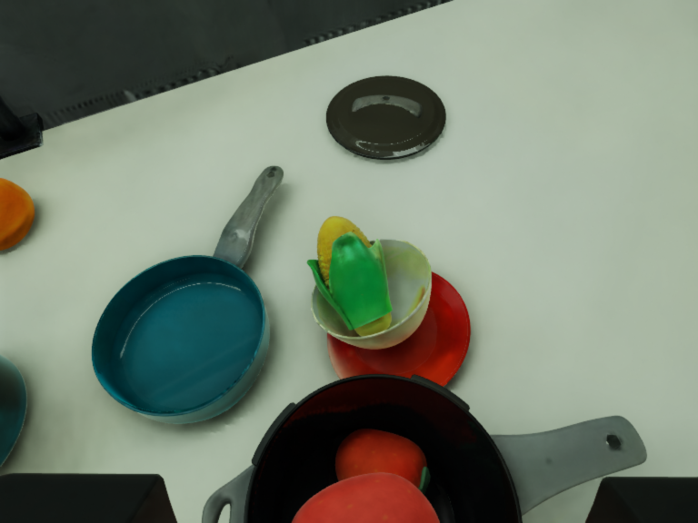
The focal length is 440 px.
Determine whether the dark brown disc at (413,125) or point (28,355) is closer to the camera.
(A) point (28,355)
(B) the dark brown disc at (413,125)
A
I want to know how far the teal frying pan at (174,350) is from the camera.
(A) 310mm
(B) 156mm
A
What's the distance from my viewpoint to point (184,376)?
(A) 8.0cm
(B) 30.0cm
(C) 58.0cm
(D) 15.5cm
B
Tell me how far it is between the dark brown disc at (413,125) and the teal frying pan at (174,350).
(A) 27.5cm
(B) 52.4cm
A
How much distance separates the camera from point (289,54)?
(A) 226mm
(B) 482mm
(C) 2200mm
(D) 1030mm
B
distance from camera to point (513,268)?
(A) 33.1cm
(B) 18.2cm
A
